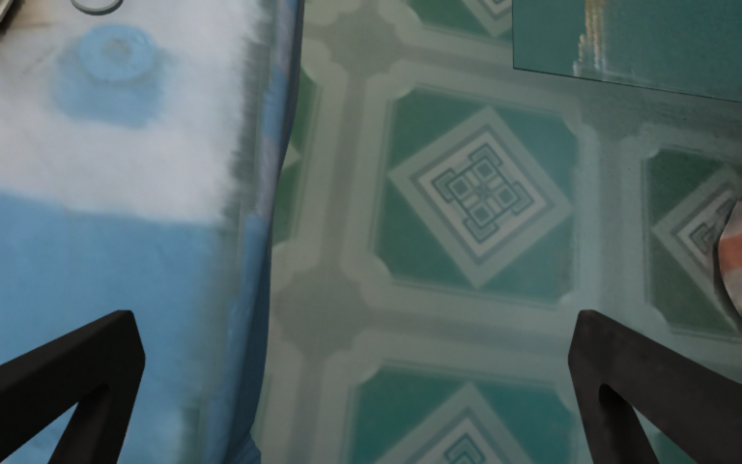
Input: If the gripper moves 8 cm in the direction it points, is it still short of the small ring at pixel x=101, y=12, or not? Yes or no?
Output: yes
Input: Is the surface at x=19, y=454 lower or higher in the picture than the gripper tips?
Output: lower
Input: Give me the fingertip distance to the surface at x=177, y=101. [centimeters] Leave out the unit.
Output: 14
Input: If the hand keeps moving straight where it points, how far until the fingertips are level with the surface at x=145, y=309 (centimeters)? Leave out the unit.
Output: 6
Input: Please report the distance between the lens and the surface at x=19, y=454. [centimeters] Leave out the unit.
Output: 17
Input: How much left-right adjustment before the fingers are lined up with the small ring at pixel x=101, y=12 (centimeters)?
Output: 10 left
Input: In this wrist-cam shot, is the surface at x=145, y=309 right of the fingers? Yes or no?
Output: no
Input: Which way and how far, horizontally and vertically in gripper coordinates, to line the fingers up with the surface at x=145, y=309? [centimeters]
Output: 7 left, 4 down
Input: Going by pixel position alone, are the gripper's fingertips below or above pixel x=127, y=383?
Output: above
